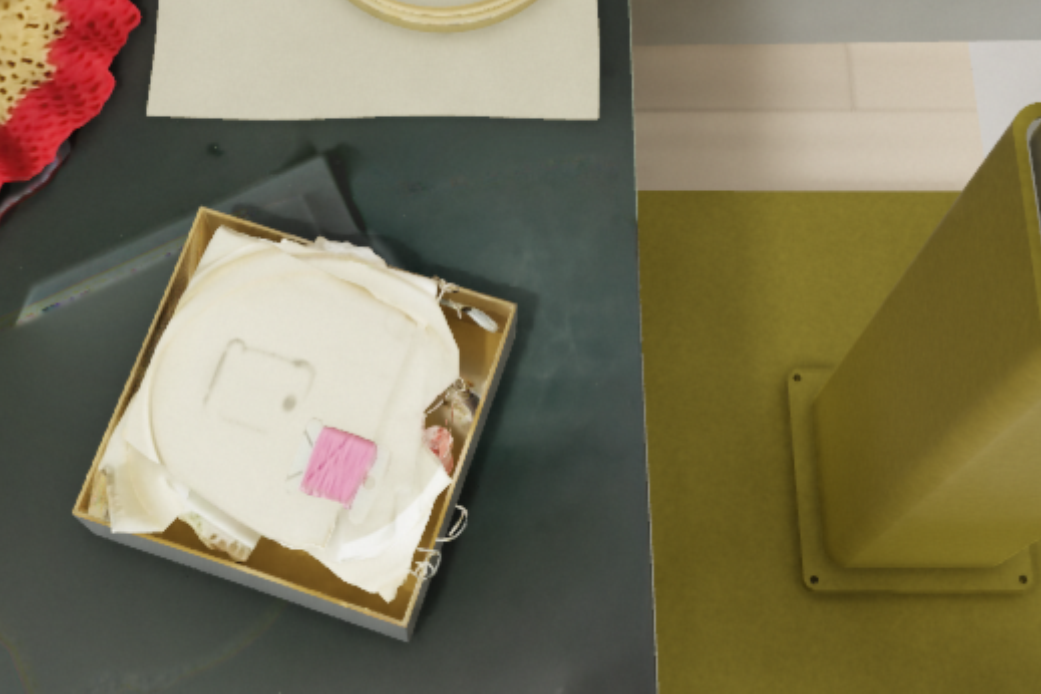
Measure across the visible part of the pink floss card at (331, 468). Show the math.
True size ≈ 4.1 cm
Endpoints: (297, 455), (380, 488)
Apparent size = √((380 − 297)² + (488 − 455)²) = 89 px
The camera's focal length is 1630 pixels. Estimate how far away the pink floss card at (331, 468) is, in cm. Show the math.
Distance from the camera = focal length × true size / apparent size = 1630 × 4.1 / 89 = 75.1 cm
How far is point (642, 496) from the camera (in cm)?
78.9
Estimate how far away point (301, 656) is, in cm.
75.8
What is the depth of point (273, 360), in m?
0.75
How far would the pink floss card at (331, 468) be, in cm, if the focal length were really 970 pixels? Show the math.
Distance from the camera = focal length × true size / apparent size = 970 × 4.1 / 89 = 44.7 cm
